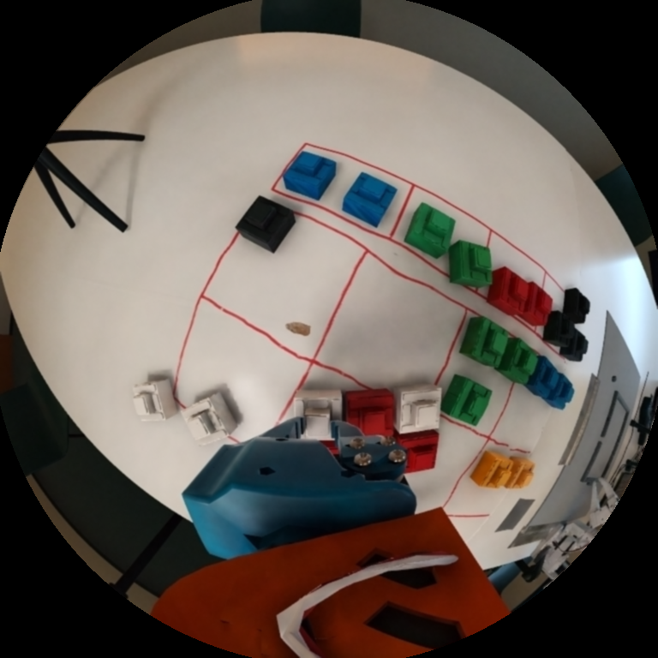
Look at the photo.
Question: Tell me the distance between the camera and point <157, 466>.
A. 25 centimetres
B. 17 centimetres
Answer: B.

Question: What is the true 3D distance from the black block near <555, 336> to the orange block near <493, 469>?
A. 43 centimetres
B. 14 centimetres
C. 21 centimetres
D. 30 centimetres
Answer: B.

Question: How far is the blue block near <373, 202> from me, looking through this camera?
A. 44 centimetres
B. 26 centimetres
C. 9 centimetres
D. 15 centimetres
Answer: D.

Question: Report the depth value at the black block near <555, 336>.
A. 16 centimetres
B. 5 centimetres
C. 9 centimetres
D. 27 centimetres
Answer: A.

Question: How far do you reckon point <157, 466> is from the white block near <218, 416>?
A. 21 centimetres
B. 13 centimetres
C. 56 centimetres
D. 34 centimetres
Answer: B.

Question: Which has the larger depth value, the green block near <490, 343> or point <180, 361>?
A. the green block near <490, 343>
B. point <180, 361>
Answer: B.

